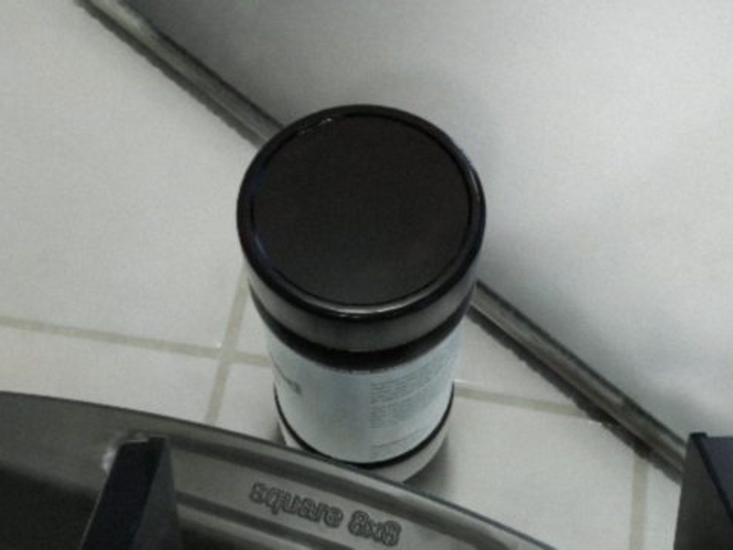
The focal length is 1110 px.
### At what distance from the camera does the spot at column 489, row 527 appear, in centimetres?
I'd estimate 20.3 centimetres.

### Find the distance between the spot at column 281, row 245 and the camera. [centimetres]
I'd estimate 19.2 centimetres.

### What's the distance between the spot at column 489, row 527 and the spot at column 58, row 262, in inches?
6.4 inches

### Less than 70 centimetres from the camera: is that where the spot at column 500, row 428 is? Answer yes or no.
yes

